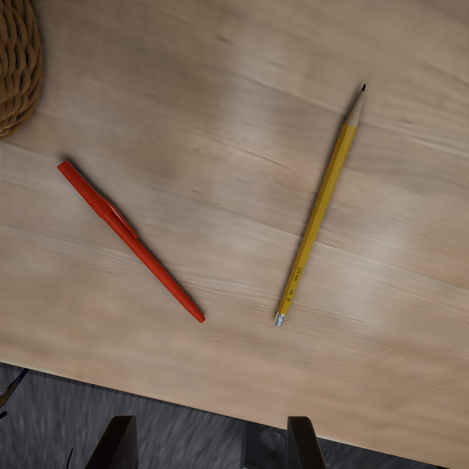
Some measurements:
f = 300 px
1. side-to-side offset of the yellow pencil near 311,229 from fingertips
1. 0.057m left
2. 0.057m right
2. 0.057m right
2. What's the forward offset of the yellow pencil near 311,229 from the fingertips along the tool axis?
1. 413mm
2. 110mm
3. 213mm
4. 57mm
2. 110mm
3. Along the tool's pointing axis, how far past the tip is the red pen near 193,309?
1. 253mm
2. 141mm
2. 141mm
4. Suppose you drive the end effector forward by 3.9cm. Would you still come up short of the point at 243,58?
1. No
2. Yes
2. Yes
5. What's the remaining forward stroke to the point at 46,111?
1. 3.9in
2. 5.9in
1. 3.9in
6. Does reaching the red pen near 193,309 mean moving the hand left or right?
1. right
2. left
2. left
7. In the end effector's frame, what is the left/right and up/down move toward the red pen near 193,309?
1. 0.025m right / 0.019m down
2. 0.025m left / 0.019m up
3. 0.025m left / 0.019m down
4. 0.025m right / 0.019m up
3. 0.025m left / 0.019m down
